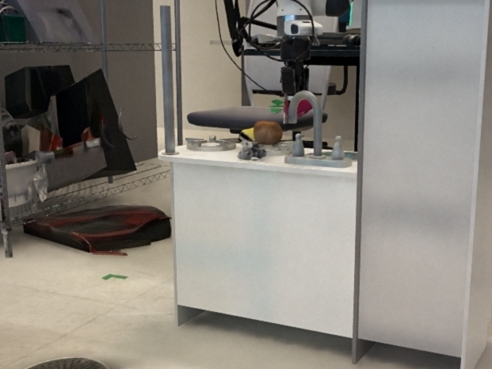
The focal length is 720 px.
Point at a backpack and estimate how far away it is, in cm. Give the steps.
Location: (127, 219)
Opposite edges: (23, 230), (170, 230)
Span in pixels = 170 - 23 = 147 px
Real span: about 56.3 cm
Distance from the camera = focal length * real span / span in pixels = 720 * 56.3 / 147 = 275.8 cm
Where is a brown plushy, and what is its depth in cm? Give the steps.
Location: (266, 131)
Opposite edges: (253, 133), (282, 133)
Span in pixels = 282 - 253 = 29 px
Real span: about 7.4 cm
Distance from the camera = focal length * real span / span in pixels = 720 * 7.4 / 29 = 183.7 cm
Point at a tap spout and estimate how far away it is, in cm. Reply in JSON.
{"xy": [318, 132], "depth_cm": 162.7}
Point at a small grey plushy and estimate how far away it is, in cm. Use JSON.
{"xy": [248, 152], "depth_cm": 168.8}
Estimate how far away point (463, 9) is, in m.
1.383
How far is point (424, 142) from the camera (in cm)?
147.4
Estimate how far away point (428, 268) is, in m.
1.530
